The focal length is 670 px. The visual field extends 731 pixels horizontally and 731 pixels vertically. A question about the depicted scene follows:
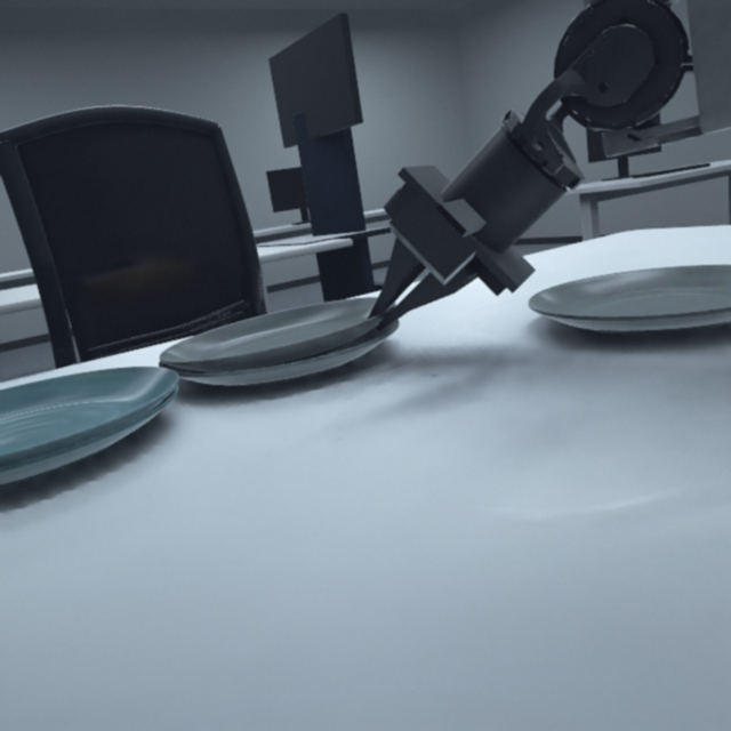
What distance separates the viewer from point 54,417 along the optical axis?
0.427 m

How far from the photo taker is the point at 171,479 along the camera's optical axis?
31.8cm

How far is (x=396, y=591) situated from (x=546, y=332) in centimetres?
32.4

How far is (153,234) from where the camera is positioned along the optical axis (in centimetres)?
119.9

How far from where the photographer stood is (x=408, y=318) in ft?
2.054

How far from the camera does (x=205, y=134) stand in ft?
4.082

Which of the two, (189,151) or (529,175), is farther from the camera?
(189,151)

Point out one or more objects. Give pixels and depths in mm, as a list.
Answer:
- teal plate [85, 416]: 418 mm
- grey plate [635, 313]: 484 mm

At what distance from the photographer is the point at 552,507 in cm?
23.5

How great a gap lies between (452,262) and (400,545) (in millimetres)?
169

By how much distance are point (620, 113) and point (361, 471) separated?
0.781 ft

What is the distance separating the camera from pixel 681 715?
14.0 centimetres

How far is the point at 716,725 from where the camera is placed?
0.137 metres

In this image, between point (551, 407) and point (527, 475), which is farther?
point (551, 407)

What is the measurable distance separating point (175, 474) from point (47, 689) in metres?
0.146

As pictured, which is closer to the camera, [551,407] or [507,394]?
[551,407]

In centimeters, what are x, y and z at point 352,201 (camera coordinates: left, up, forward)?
(4.7, 58.2, 237.2)

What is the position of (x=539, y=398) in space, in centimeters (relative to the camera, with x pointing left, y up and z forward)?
(-9.1, -1.7, 35.0)
